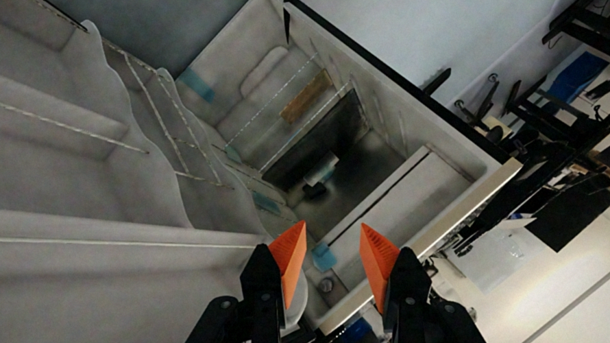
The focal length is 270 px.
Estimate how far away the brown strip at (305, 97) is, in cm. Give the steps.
Real size ≈ 18.6 cm
Endpoints: (284, 119), (328, 75)
Size in pixels = √((328 − 284)² + (119 − 75)²) = 62 px
Depth = focal length × real size ÷ size in pixels = 270 × 18.6 ÷ 62 = 81.0 cm
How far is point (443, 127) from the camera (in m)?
0.473
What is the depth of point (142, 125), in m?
0.573
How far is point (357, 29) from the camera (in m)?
1.068
